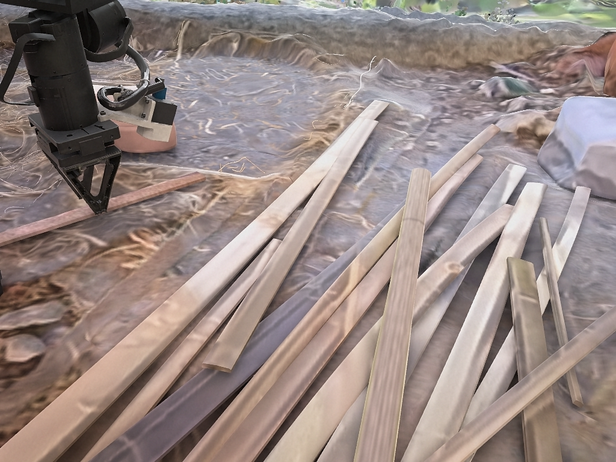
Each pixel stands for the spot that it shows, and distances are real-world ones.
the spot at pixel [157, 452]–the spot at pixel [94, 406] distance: 68 mm
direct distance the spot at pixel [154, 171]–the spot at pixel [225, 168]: 104 mm
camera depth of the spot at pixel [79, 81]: 604 mm
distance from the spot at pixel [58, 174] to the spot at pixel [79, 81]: 209 mm
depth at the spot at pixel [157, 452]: 396 mm
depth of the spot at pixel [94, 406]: 433 mm
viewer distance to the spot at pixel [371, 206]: 791 mm
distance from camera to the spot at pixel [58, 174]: 776 mm
